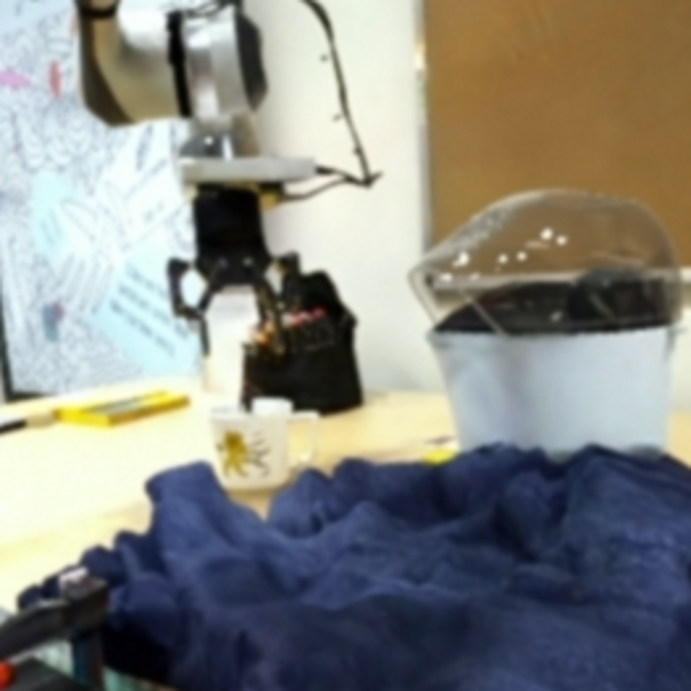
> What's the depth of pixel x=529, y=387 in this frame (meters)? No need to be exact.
0.6 m or so.
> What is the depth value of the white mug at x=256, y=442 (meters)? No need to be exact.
I'd say 0.9 m.
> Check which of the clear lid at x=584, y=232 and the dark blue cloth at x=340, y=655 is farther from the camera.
The clear lid is the more distant one.
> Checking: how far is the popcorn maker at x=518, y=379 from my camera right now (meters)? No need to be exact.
The camera is 0.6 m from the popcorn maker at x=518, y=379.
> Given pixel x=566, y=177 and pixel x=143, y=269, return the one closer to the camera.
It's pixel x=566, y=177.
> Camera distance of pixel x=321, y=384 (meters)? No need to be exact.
It's roughly 1.3 m from the lens.
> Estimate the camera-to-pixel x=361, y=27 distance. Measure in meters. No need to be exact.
Estimated at 1.6 m.
